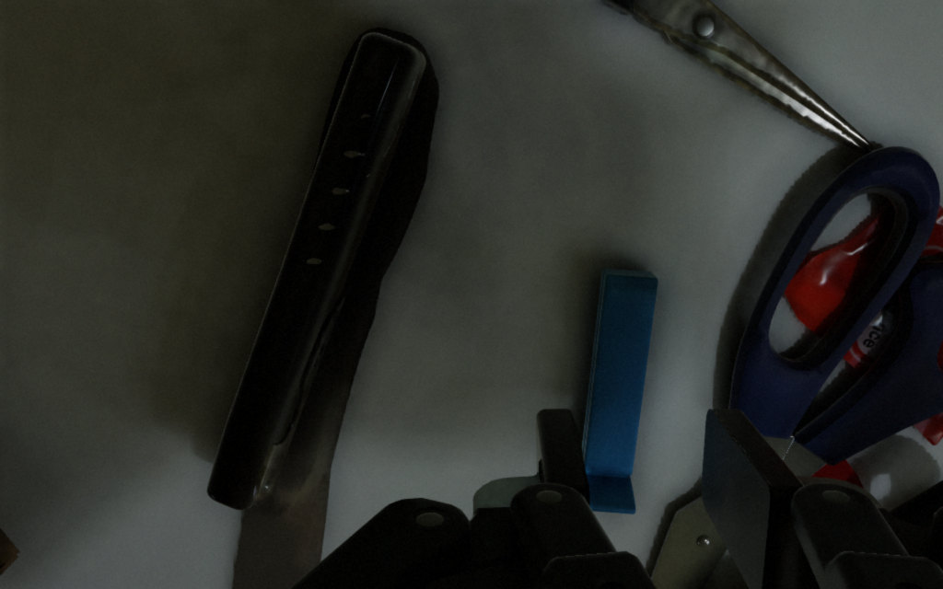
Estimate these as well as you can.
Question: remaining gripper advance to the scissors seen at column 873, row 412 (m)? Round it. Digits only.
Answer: 0.04

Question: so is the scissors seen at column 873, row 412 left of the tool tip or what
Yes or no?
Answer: no

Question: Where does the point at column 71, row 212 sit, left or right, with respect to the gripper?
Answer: left

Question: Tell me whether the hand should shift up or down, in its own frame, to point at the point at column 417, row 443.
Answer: down

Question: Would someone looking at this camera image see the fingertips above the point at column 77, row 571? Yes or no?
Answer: yes

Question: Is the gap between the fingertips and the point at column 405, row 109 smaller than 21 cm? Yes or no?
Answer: yes

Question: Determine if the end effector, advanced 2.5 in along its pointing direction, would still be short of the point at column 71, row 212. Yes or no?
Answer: no

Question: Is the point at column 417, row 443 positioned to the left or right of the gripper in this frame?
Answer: left

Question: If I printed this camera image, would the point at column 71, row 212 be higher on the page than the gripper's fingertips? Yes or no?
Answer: yes

